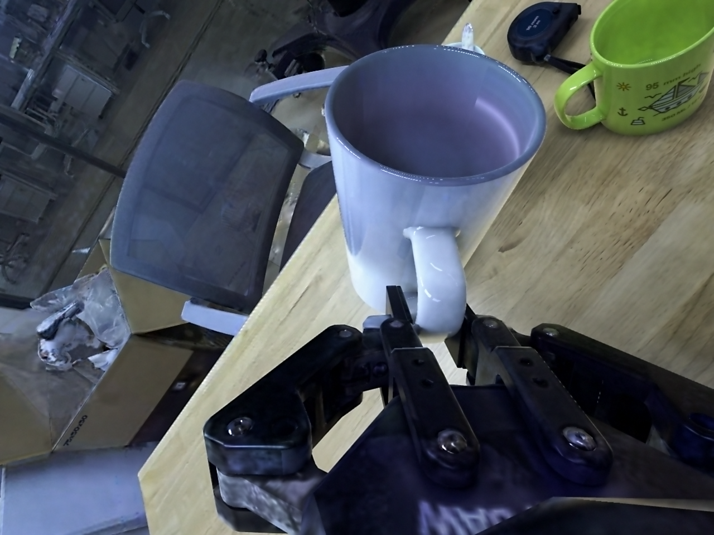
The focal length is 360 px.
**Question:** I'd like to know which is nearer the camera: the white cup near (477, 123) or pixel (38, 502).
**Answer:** the white cup near (477, 123)

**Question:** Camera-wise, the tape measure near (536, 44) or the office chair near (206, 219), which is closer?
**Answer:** the tape measure

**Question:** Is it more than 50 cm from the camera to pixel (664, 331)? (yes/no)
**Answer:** no

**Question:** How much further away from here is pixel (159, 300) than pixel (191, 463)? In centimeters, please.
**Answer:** 80.3 cm

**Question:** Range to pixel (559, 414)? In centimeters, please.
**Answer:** 7.7 cm

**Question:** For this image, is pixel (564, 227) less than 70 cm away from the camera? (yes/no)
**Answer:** yes

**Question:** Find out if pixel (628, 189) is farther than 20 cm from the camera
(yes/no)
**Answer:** yes

